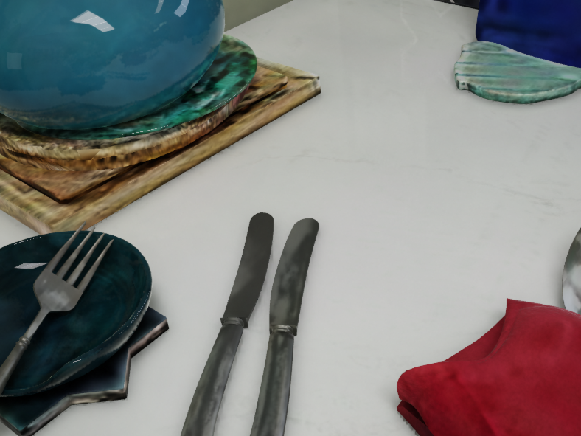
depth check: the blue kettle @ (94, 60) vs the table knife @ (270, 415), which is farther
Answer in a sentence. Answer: The blue kettle is the more distant one.
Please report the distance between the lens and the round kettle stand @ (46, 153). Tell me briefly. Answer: Looks like 59.1 centimeters.
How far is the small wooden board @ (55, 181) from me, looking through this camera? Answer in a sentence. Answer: It's 58.3 centimeters away.
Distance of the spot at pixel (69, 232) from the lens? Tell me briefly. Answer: Maybe 51.0 centimeters.
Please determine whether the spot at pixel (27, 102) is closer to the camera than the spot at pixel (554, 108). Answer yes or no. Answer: yes
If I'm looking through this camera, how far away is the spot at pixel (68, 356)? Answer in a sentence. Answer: I'd estimate 44.2 centimeters.
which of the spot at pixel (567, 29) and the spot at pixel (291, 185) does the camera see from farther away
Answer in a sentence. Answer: The spot at pixel (567, 29) is the more distant one.
